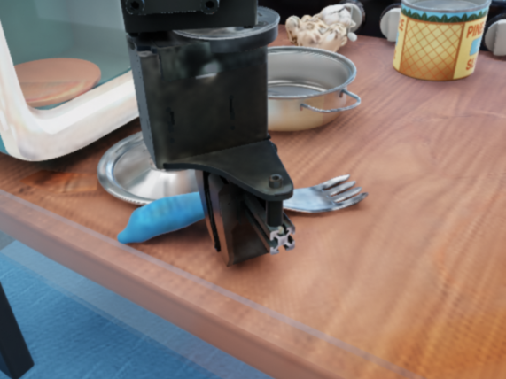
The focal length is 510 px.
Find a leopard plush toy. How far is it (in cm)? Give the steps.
Location: (330, 19)
Edges: (289, 40), (354, 22)
Span in pixels = √((354 − 289)² + (40 − 22)²) = 67 px
Actual span ≈ 6.4 cm
Depth = focal length × actual span / span in pixels = 510 × 6.4 / 67 = 48.7 cm
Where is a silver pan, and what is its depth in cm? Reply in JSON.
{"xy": [295, 76], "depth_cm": 41.7}
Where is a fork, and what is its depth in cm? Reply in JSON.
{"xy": [190, 206], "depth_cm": 25.8}
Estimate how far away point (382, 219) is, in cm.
27.1
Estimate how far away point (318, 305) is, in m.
0.22
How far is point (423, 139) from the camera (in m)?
0.34
